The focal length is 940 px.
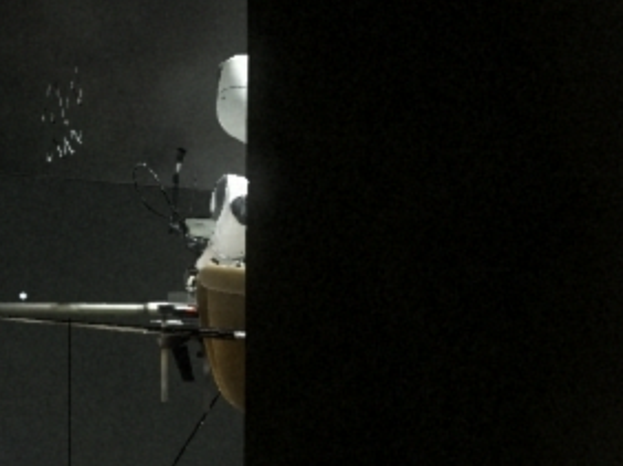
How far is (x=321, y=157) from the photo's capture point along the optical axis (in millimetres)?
1079

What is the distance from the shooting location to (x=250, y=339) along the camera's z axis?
4.036ft

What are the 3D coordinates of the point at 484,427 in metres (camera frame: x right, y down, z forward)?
(0.150, 0.167, 0.787)

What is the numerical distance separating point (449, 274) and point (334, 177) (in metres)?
0.24

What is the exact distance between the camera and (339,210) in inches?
40.80

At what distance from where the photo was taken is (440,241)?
2.831 ft

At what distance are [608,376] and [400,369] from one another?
0.28 metres

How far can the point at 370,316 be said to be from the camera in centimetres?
96.7

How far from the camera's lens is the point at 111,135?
10.767 feet

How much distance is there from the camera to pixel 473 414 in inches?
31.59

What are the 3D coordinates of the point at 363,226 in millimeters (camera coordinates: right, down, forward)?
(55, -6, 988)

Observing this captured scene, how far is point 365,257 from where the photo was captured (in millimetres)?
981

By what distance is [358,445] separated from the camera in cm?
97.3

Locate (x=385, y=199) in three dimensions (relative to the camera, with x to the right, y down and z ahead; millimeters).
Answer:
(75, -32, 952)
